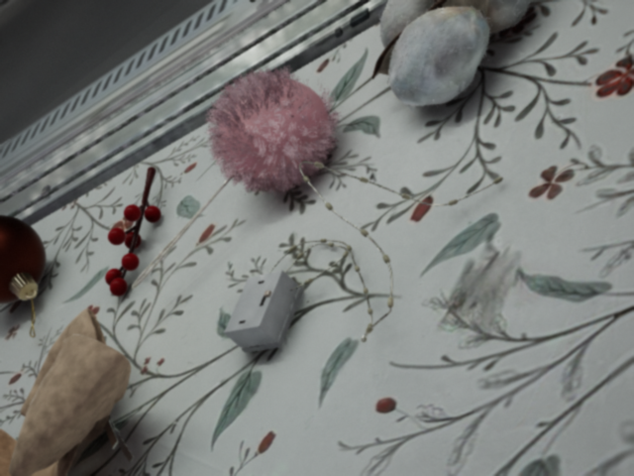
1. Tell me which of the red berry sprig seen at [117, 284] and the beige fabric bow seen at [97, 375] is more distant from the lens.
It would be the red berry sprig.
2. Need depth of point [324, 351] from the camera.
The camera is 35.6 centimetres from point [324, 351].
3. What's the straight distance from point [611, 237] over to the pink pompom ball seen at [265, 129]?
That's roughly 16.9 centimetres.
4. Estimate depth: the pink pompom ball seen at [265, 129].
Estimated at 42.3 centimetres.
5. Looking at this photo, what's the depth of point [117, 78]?
About 69.4 centimetres from the camera.
6. I'm trying to tell which is farther from the camera, point [478, 214] or point [277, 206].
Point [277, 206] is the farther one.
7. is point [611, 237] more distant from the lens than point [264, 192]
No
8. Could you estimate how far point [196, 181] is from the camera?
It's 51.5 centimetres away.
